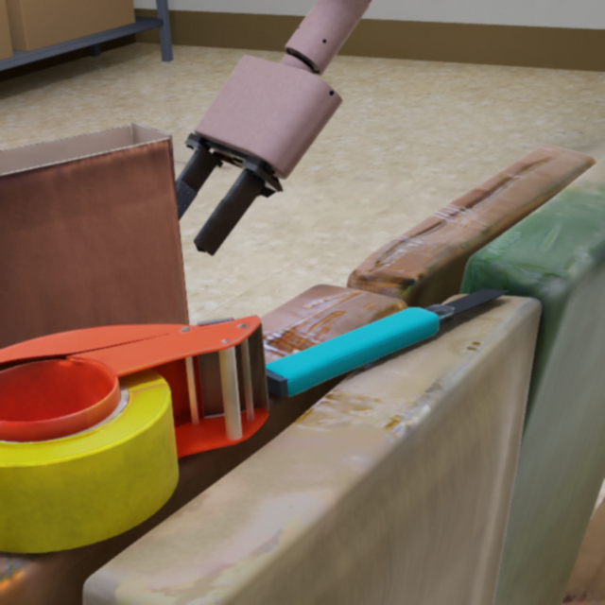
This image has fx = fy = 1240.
hey which is further back, the orange tape dispenser at (x=77, y=444) or the blue utility knife at (x=412, y=323)
blue utility knife

Tell me how far into the scene the surface at (x=17, y=354) sits, measured from the camera. Use centimeters.
69.0

Which is nearer to us in this shot, the surface at (x=589, y=567) or the surface at (x=53, y=309)?
surface at (x=53, y=309)

Find the depth of the surface at (x=492, y=344). Use centimeters.
81.4

